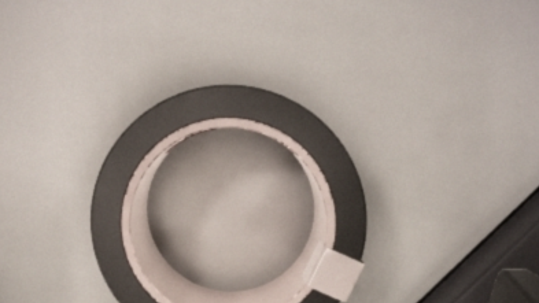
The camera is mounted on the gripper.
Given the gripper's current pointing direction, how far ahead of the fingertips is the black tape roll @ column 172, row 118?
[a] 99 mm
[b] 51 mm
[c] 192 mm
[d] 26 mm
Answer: [d] 26 mm
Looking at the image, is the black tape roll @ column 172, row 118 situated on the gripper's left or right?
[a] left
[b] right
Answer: [a] left
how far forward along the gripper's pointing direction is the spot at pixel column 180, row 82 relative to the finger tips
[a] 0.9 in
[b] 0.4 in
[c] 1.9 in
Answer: [c] 1.9 in
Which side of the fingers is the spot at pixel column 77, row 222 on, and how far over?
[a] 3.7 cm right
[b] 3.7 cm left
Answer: [b] 3.7 cm left
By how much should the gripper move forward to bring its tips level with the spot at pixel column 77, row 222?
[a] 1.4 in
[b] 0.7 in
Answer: [a] 1.4 in
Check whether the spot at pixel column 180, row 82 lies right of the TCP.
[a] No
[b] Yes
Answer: [a] No
